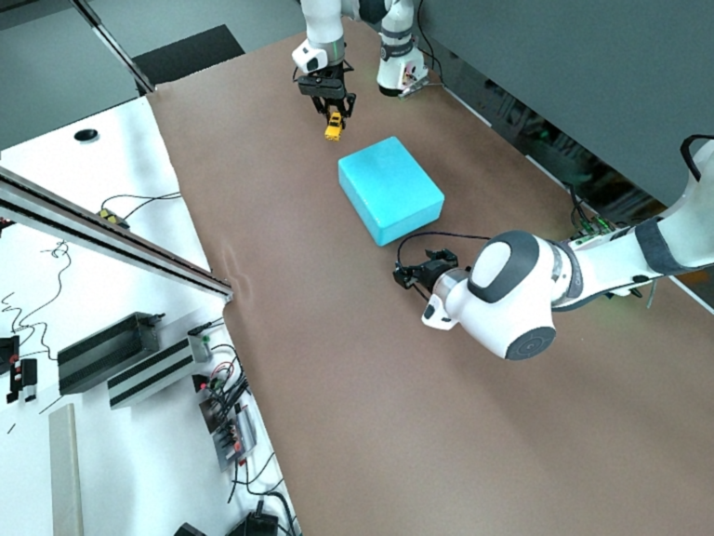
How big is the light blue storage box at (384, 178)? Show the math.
Real size ≈ 32.4 cm
Opposite edges: (366, 148), (415, 228)
Apparent size = √((415 - 366)² + (228 - 148)²) = 94 px
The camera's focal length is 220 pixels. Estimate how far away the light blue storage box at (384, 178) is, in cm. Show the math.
Depth = focal length · real size / apparent size = 220 · 32.4 / 94 = 75.8 cm
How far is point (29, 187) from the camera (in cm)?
29.2
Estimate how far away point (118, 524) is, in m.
0.539
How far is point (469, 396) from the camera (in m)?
0.578
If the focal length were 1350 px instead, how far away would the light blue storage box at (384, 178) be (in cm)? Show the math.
Depth = focal length · real size / apparent size = 1350 · 32.4 / 94 = 465.3 cm
